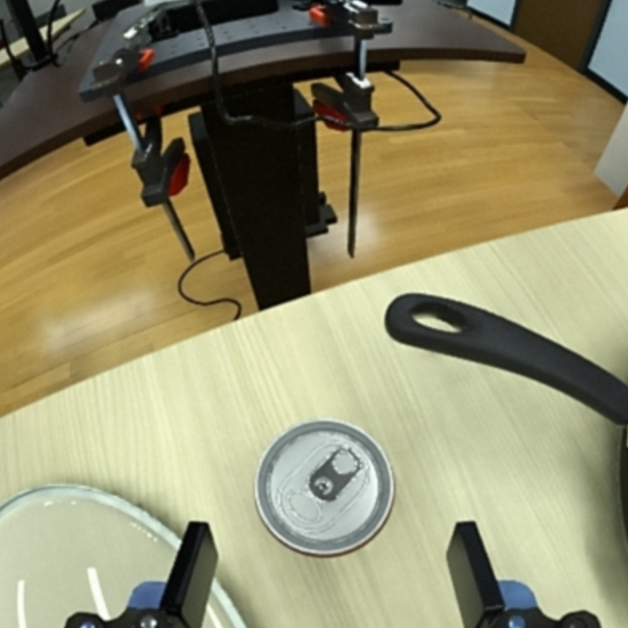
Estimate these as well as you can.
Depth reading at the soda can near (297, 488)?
The photo places the soda can near (297, 488) at a depth of 0.136 m.
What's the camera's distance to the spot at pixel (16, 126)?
By my estimate, the spot at pixel (16, 126) is 0.284 m from the camera.
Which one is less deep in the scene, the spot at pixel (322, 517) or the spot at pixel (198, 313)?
Between the spot at pixel (322, 517) and the spot at pixel (198, 313), the one more in the foreground is the spot at pixel (322, 517).
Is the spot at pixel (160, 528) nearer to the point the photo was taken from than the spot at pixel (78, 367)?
yes
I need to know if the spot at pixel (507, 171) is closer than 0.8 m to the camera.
no
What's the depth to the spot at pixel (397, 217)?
The spot at pixel (397, 217) lies at roughly 1.351 m from the camera.
